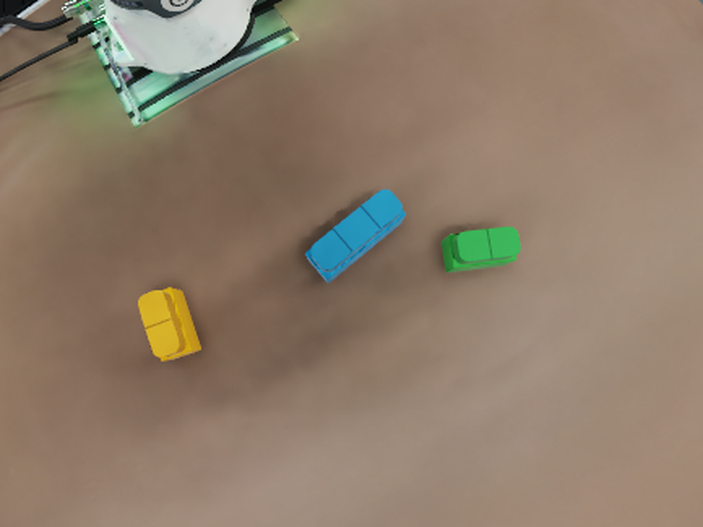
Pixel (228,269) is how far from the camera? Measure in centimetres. ~49 cm
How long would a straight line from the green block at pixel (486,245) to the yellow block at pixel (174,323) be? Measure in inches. ~11 in
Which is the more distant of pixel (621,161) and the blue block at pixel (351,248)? pixel (621,161)
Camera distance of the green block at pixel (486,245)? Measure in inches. ~17 in
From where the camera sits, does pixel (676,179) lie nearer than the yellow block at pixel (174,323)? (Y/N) N
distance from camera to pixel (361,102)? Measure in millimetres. ~516 mm
